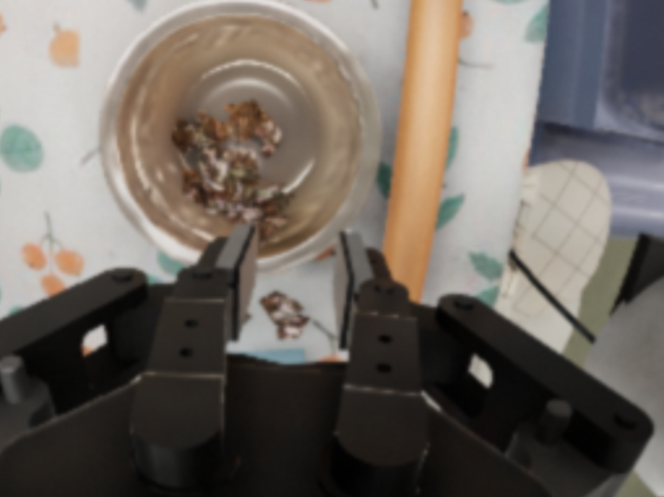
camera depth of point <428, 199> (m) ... 0.24
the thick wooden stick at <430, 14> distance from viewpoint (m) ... 0.21
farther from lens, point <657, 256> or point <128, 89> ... point <657, 256>
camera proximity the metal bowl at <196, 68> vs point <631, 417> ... point <631, 417>
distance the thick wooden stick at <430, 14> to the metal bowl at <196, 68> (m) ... 0.12
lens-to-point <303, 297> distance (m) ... 0.29
